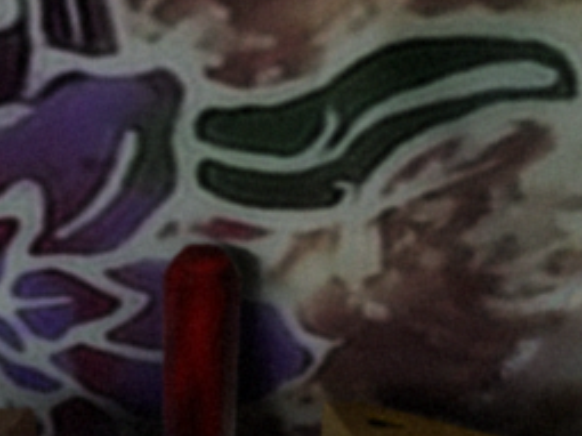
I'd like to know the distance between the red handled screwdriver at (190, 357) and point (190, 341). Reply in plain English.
A string stretched from the red handled screwdriver at (190, 357) to point (190, 341) would measure 0.3 cm.
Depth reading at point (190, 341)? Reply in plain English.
Along the camera's viewing axis, point (190, 341) is 12.3 cm out.
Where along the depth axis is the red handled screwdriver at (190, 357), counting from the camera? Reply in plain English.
Measured from the camera, the red handled screwdriver at (190, 357) is 12.5 cm away.
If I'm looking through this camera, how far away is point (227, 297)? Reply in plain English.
The depth of point (227, 297) is 12.0 cm.
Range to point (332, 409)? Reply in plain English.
Point (332, 409) has a depth from the camera of 12.9 cm.
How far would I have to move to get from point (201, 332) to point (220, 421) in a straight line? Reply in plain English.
From point (201, 332) to point (220, 421) it is 1.8 cm.
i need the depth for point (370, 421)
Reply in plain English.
From where the picture was taken, point (370, 421) is about 12.7 cm away.
